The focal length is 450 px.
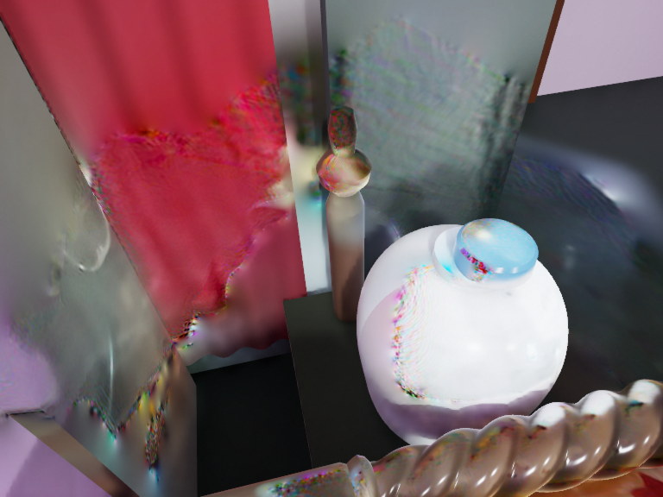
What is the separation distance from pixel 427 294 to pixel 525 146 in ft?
4.684

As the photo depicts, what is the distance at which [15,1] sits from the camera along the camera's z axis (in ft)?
1.608

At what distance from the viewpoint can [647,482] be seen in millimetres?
502

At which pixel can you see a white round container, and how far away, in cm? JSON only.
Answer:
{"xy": [419, 305], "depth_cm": 51.8}

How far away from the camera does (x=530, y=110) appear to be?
6.241ft

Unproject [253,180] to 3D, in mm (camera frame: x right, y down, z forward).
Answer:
(-127, -110, 737)

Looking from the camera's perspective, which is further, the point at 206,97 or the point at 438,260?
the point at 206,97

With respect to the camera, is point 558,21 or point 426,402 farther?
point 558,21

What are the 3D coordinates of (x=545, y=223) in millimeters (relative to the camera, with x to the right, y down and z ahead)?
(672, -80, 1423)

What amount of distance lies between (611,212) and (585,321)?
1.563 feet

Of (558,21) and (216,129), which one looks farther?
(558,21)

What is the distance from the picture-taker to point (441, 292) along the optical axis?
1.685ft

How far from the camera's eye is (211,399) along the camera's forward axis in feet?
3.477

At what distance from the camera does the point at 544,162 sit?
164.4 cm

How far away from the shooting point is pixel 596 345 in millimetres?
1111

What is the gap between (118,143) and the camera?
0.643 m

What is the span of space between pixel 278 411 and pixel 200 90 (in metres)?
0.725

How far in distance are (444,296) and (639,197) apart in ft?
4.384
